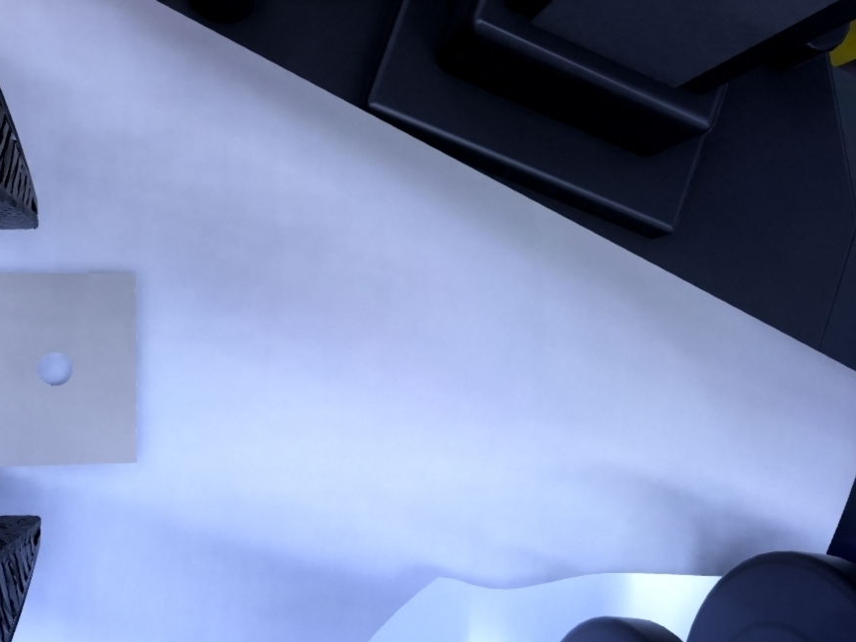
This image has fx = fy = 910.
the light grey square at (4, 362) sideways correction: Left by 13 mm
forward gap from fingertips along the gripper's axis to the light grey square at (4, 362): 14 mm
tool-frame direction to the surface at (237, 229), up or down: Up
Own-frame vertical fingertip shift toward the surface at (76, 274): Up
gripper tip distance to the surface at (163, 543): 55 mm
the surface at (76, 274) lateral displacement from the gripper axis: Right by 2 mm
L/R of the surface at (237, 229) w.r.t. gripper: Right
